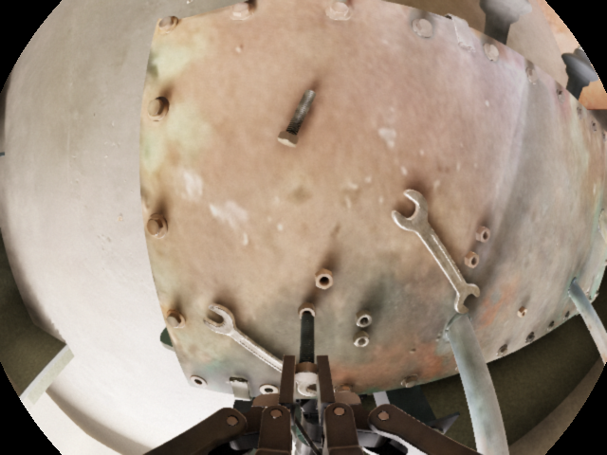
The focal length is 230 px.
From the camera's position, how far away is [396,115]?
16.2 centimetres

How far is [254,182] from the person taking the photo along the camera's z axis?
17.4 cm

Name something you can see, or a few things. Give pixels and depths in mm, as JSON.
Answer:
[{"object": "wrench", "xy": [425, 233], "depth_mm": 179}, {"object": "hex bolt", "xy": [303, 368], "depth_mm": 107}, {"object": "grey clip", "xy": [241, 388], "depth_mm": 223}, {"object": "grey metal structure", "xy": [478, 391], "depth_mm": 135}]

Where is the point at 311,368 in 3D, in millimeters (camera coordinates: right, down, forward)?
(4, 76, 108)

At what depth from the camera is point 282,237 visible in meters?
0.184

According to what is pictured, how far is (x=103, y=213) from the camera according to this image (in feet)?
3.913

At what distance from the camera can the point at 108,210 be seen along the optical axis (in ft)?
3.902

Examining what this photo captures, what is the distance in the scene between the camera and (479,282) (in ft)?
0.648

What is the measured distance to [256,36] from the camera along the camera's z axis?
14.5cm

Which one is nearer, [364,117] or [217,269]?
[364,117]

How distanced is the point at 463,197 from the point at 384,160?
0.291 feet

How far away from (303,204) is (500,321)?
31.1 centimetres

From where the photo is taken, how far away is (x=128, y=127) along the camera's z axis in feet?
3.452

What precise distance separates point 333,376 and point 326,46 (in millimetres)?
330

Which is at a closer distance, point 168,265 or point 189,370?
point 168,265

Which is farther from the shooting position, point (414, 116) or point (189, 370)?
point (189, 370)

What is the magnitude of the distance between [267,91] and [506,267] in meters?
0.316

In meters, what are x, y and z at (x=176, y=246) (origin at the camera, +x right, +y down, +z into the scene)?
(-0.115, 0.018, 0.186)
